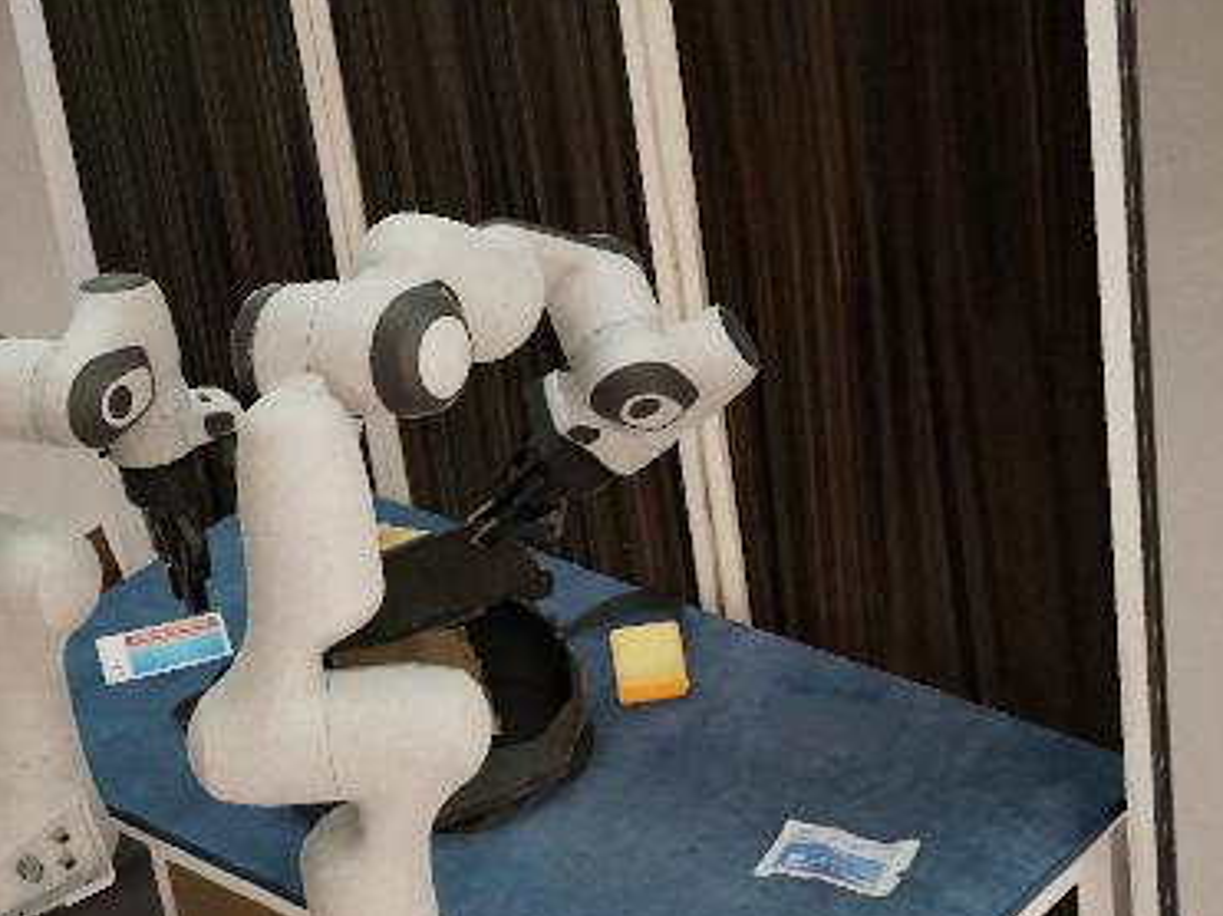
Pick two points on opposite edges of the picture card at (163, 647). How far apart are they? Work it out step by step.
Real size ≈ 13.7 cm
Edge pixels: (102, 661), (226, 633)
Size in pixels = sqrt((226 - 102)^2 + (661 - 633)^2) = 127 px
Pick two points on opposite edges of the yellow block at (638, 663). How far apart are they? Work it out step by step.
Real size ≈ 7.1 cm
Edge pixels: (613, 667), (682, 657)
Size in pixels = sqrt((682 - 613)^2 + (667 - 657)^2) = 70 px
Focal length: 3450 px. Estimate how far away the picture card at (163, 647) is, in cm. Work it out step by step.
Depth = focal length * real size / size in pixels = 3450 * 13.7 / 127 = 372.2 cm
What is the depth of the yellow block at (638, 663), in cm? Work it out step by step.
Depth = focal length * real size / size in pixels = 3450 * 7.1 / 70 = 349.9 cm
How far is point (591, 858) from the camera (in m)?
3.285
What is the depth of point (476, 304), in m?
2.909
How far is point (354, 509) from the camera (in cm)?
280.4
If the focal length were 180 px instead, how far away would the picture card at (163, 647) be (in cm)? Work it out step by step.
Depth = focal length * real size / size in pixels = 180 * 13.7 / 127 = 19.4 cm
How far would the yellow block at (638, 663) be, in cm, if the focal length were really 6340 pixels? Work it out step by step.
Depth = focal length * real size / size in pixels = 6340 * 7.1 / 70 = 643.1 cm
